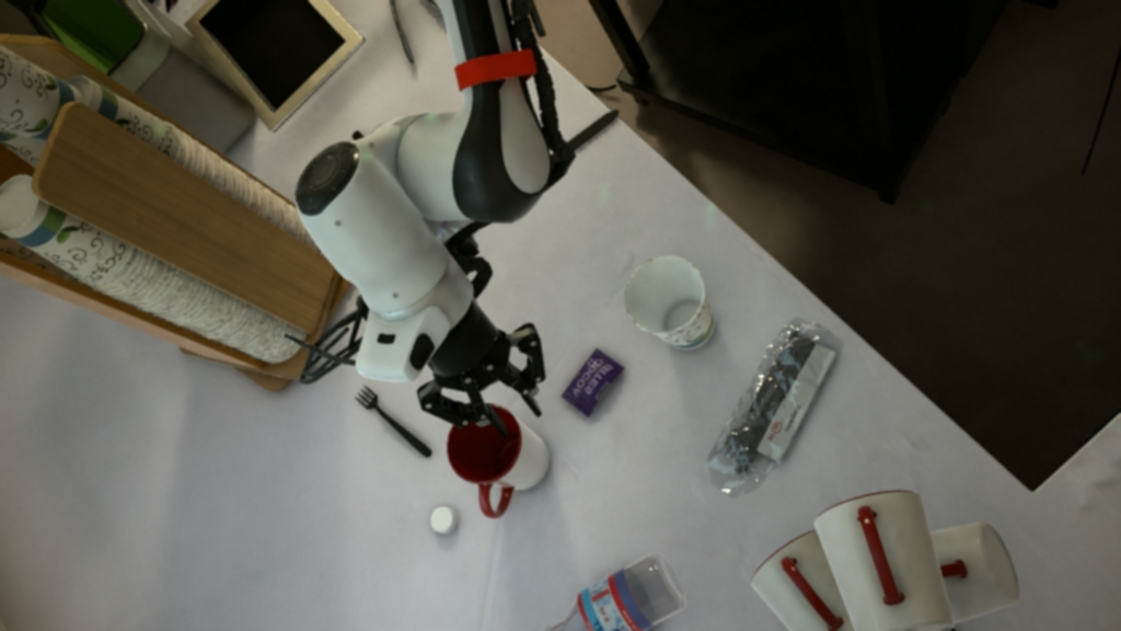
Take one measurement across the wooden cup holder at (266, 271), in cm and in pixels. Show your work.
True size ≈ 9.8 cm
Edge pixels: (154, 256), (195, 175)
Size in the image = √((195 - 154)² + (256 - 175)²) = 91 px
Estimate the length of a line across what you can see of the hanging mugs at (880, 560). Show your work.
True size ≈ 19.8 cm
Edge pixels: (765, 560), (1011, 560)
Size in the image = 1011 - 765 = 246 px
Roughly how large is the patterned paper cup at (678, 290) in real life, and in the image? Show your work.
True size ≈ 8.4 cm
Edge pixels: (655, 335), (692, 263)
Size in the image = √((692 - 655)² + (335 - 263)²) = 81 px
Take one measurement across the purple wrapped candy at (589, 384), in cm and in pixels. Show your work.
True size ≈ 6.9 cm
Edge pixels: (574, 406), (610, 357)
Size in the image = √((610 - 574)² + (406 - 357)²) = 61 px
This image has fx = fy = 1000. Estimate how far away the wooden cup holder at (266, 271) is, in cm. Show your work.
Distance = focal length × true size / size in the image = 1000 × 9.8 / 91 = 107.7 cm
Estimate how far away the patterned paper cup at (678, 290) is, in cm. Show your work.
Distance = focal length × true size / size in the image = 1000 × 8.4 / 81 = 103.7 cm
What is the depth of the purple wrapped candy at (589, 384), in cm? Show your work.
Distance = focal length × true size / size in the image = 1000 × 6.9 / 61 = 113.1 cm
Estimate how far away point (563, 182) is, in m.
1.24
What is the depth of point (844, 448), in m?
1.03
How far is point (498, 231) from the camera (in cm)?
125.3
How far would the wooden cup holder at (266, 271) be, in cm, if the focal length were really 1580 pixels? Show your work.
Distance = focal length × true size / size in the image = 1580 × 9.8 / 91 = 170.2 cm
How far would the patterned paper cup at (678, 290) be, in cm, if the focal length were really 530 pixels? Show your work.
Distance = focal length × true size / size in the image = 530 × 8.4 / 81 = 55.0 cm
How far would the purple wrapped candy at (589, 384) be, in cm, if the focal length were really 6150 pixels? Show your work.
Distance = focal length × true size / size in the image = 6150 × 6.9 / 61 = 695.7 cm
